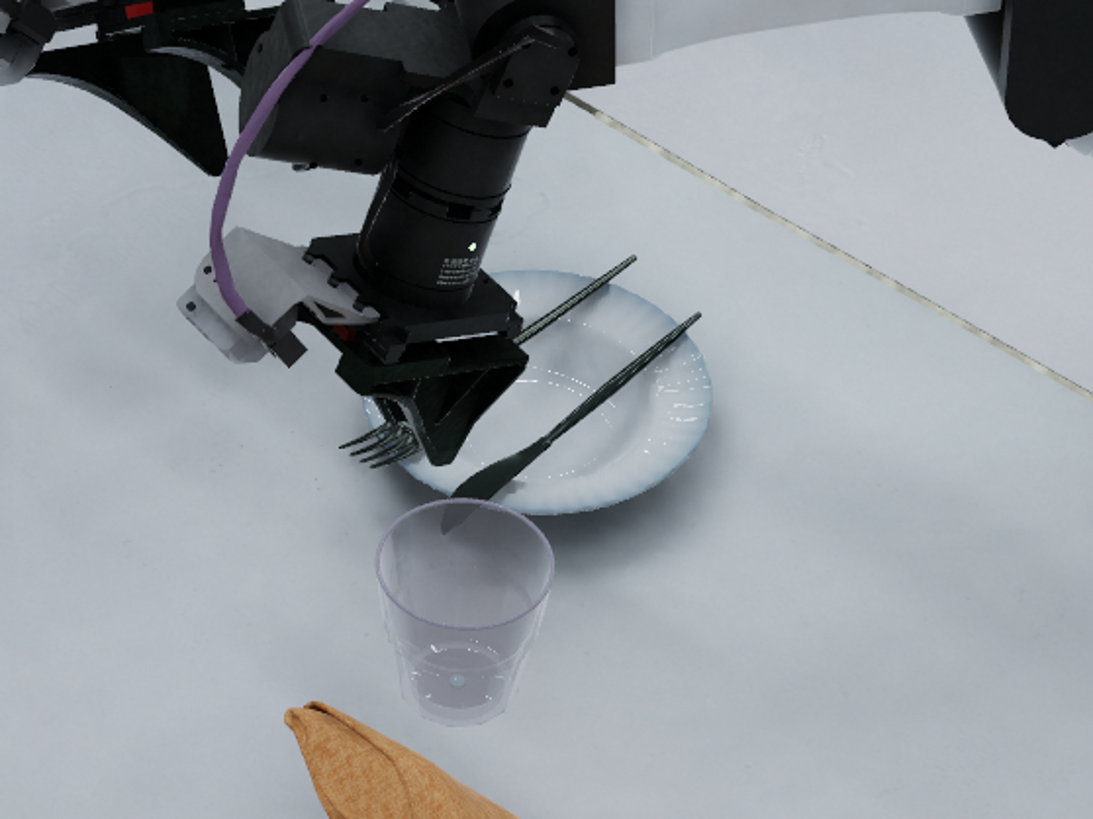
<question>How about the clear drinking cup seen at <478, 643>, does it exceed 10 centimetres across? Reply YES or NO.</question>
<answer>NO</answer>
